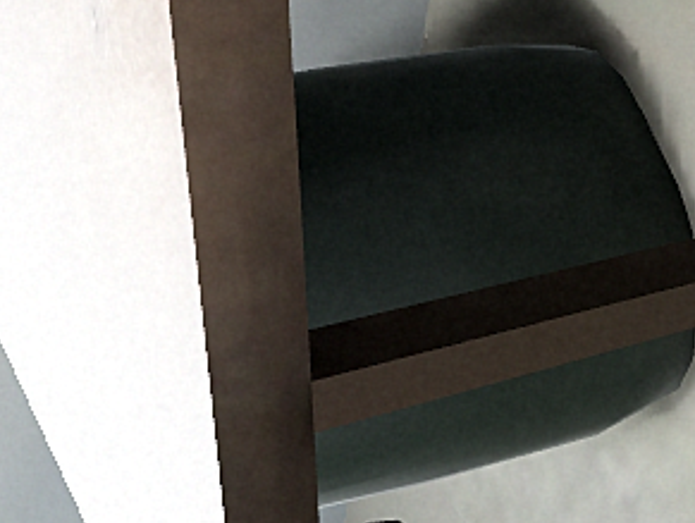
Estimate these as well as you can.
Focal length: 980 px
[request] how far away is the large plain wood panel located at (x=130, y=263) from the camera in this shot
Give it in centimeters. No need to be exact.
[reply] The camera is 19cm from the large plain wood panel located at (x=130, y=263).
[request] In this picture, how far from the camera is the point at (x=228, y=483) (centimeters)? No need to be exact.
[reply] Around 16cm.
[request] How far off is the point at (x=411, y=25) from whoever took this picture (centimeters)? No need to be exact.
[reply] I'd say 138cm.
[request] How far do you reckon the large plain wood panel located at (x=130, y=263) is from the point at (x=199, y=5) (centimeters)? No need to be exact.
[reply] About 7cm, straight-line.
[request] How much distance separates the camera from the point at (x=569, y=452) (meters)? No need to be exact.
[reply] The camera is 1.28m from the point at (x=569, y=452).
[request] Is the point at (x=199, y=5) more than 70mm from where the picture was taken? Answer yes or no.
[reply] yes
